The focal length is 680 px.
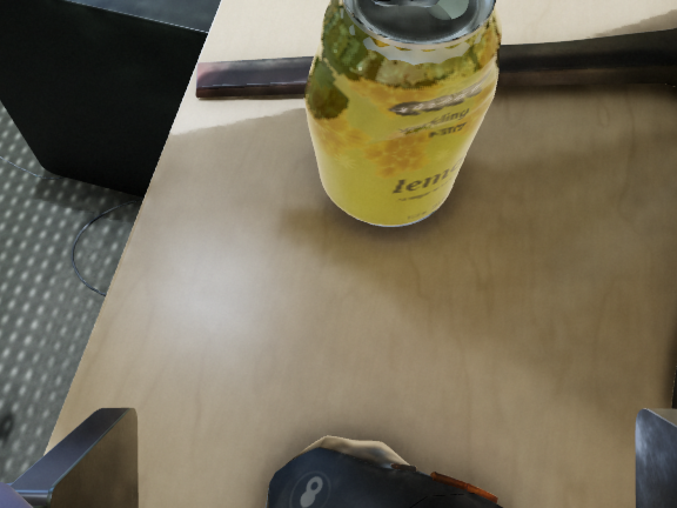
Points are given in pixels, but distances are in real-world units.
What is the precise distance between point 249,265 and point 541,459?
6.07 inches

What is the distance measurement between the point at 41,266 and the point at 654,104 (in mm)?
1050

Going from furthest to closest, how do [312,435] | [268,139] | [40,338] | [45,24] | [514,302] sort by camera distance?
1. [40,338]
2. [45,24]
3. [268,139]
4. [514,302]
5. [312,435]

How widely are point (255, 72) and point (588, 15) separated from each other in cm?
19.8

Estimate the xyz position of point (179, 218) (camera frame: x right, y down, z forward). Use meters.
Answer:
(-0.078, -0.018, 0.330)

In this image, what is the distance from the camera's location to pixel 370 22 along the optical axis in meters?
0.230

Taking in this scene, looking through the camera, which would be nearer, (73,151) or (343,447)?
(343,447)

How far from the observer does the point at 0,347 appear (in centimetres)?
109.2

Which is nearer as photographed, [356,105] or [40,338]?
[356,105]

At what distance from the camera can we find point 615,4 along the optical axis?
0.402 m

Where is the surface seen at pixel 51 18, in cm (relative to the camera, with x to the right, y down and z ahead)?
(-36.5, -30.0, 85.1)

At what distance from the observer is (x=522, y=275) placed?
0.321 metres

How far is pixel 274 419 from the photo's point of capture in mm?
287

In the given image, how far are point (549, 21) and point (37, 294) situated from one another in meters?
0.996

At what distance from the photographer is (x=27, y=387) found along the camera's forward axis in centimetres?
106.5

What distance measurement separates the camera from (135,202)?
1.222m

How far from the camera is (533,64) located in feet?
1.191
